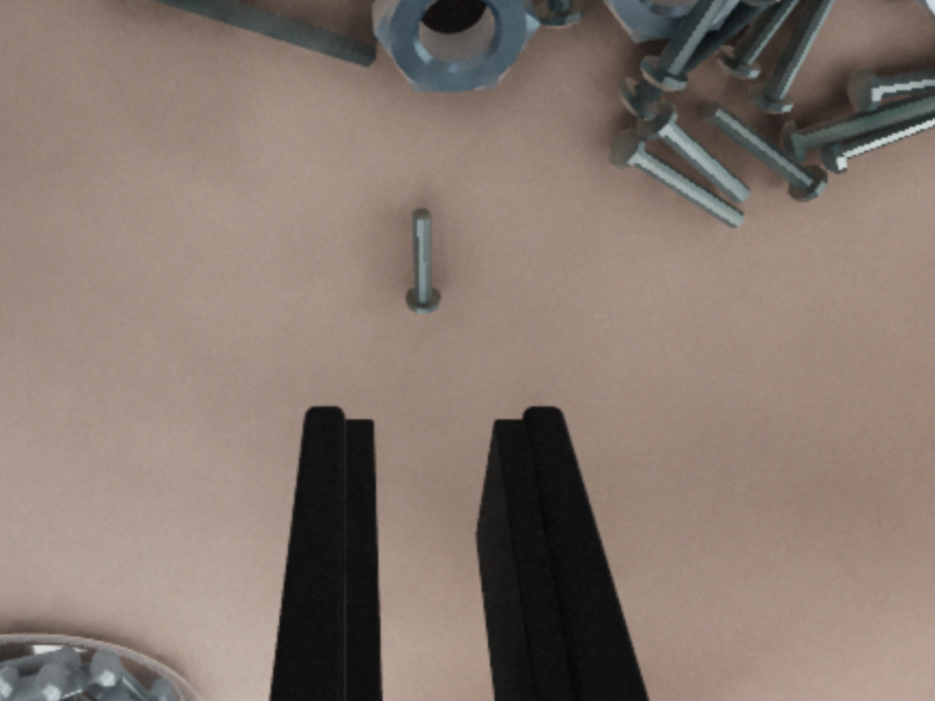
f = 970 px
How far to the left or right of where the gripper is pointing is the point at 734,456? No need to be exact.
The lateral offset of the point at 734,456 from the gripper fingertips is 3 inches right.
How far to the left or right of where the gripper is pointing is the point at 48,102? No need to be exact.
The lateral offset of the point at 48,102 from the gripper fingertips is 2 inches left.
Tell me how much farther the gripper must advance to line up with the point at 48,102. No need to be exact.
Ignoring sideways offset, the point at 48,102 is ahead of the fingertips along the approach axis by 2 inches.
